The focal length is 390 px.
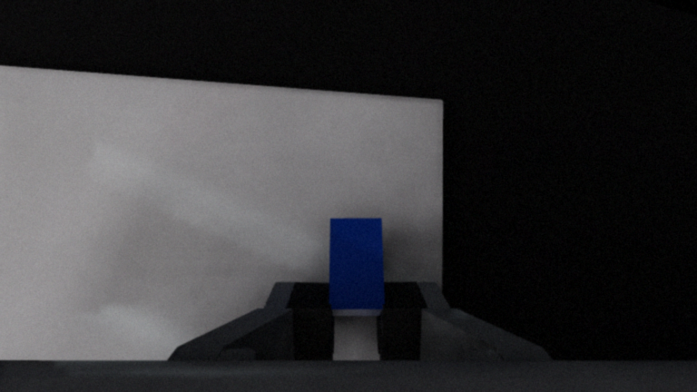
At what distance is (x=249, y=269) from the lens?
11.5 centimetres

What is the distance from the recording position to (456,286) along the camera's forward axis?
0.391 feet

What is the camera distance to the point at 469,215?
12.8cm

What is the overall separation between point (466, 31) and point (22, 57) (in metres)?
0.174

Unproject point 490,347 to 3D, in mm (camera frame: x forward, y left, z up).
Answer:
(67, -24, -26)

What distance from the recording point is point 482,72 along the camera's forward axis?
0.149m

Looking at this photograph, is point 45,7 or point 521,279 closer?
point 521,279

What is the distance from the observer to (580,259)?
0.122 metres

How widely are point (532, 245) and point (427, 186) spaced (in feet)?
0.124

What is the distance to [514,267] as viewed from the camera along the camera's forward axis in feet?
0.398

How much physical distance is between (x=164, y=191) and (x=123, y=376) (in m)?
0.087

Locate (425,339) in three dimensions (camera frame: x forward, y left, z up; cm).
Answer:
(8.3, -1.6, -3.0)

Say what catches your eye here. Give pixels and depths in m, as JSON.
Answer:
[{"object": "blue rectangular block", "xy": [354, 273], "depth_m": 0.088}]

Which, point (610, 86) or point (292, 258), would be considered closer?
point (292, 258)

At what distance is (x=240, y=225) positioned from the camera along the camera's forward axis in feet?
0.393

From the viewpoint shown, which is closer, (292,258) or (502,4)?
(292,258)

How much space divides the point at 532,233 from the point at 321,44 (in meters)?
0.104

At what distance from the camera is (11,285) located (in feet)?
0.371
